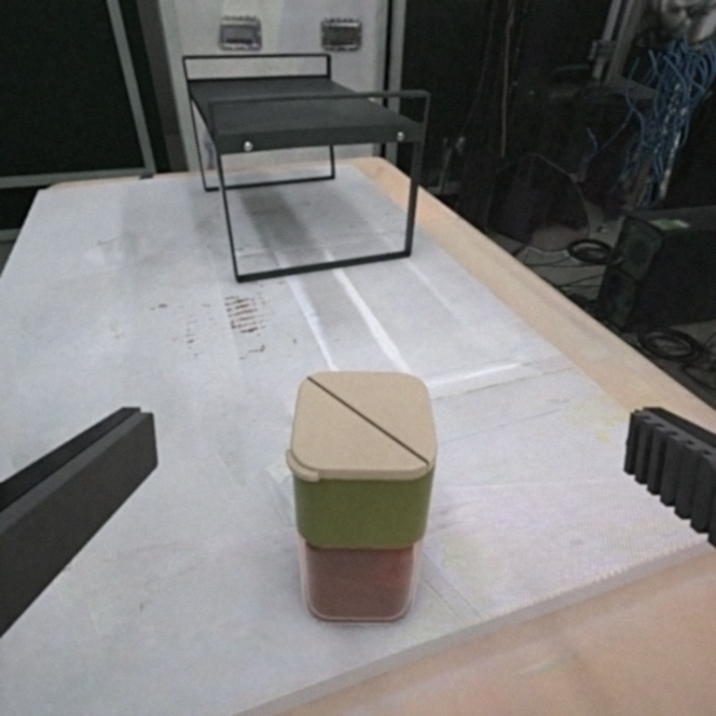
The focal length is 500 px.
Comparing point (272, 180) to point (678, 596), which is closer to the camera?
point (678, 596)

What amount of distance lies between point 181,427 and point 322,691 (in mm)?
205

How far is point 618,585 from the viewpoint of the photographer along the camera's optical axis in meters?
0.303

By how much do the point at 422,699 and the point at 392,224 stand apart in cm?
56.5

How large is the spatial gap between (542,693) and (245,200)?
27.30 inches

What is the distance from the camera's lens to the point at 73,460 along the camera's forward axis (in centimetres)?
7.4

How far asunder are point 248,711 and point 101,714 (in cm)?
6.7

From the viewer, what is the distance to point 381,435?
7.93 inches

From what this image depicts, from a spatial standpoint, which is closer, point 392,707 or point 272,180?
point 392,707

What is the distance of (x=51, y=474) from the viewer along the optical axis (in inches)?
2.73

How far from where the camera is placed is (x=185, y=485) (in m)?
0.334

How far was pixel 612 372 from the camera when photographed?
46.9 centimetres

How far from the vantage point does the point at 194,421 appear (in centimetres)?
38.1

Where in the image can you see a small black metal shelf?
[281,119]

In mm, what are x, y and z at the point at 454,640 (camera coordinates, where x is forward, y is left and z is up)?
(269, -52, -152)

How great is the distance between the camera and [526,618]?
0.284 meters

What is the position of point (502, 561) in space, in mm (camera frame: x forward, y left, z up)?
(294, -85, -120)

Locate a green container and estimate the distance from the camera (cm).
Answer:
[333, 454], 19.3 cm

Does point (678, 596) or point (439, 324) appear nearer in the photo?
point (678, 596)
